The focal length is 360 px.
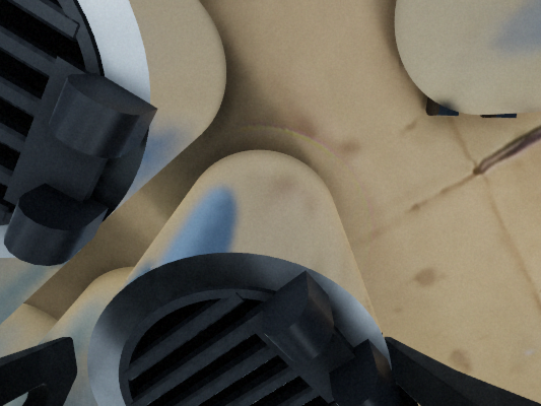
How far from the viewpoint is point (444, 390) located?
7.6cm

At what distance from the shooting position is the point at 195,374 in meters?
0.10

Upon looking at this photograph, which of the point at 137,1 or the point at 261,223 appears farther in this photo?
the point at 261,223

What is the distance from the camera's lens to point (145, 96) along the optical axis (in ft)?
0.24

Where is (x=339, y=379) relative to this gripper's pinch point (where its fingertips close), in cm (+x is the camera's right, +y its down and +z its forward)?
(3.1, -0.6, -2.9)

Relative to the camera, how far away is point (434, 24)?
121mm

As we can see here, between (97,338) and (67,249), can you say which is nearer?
(67,249)

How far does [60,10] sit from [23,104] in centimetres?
2.0

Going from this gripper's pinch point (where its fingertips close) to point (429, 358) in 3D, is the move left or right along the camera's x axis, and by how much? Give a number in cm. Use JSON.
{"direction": "right", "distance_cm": 5.4}

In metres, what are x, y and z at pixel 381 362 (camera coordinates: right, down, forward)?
(0.027, 0.039, 0.090)

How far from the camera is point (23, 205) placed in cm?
6.9

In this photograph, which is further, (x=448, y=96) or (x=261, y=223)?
(x=448, y=96)

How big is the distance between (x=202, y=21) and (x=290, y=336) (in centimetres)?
11.8

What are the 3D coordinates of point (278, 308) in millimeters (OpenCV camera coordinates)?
(2, 24, 82)

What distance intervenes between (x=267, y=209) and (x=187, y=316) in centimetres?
3.8

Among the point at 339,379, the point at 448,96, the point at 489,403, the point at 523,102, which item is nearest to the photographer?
the point at 489,403

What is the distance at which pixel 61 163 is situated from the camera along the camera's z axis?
0.250 ft

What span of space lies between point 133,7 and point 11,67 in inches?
1.14

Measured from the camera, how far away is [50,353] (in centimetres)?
10.5

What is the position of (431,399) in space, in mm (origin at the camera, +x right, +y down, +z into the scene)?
(36, 44, 81)

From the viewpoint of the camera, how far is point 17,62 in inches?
2.93

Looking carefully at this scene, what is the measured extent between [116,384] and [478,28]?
0.461 ft

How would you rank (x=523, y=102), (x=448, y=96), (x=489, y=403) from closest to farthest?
(x=489, y=403)
(x=523, y=102)
(x=448, y=96)

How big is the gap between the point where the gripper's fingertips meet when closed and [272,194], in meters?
0.06

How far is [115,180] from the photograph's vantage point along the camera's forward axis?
8.1cm

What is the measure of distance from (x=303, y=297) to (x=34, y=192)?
59 mm

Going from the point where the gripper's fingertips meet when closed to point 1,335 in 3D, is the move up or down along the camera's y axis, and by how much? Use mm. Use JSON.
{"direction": "down", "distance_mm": 24}
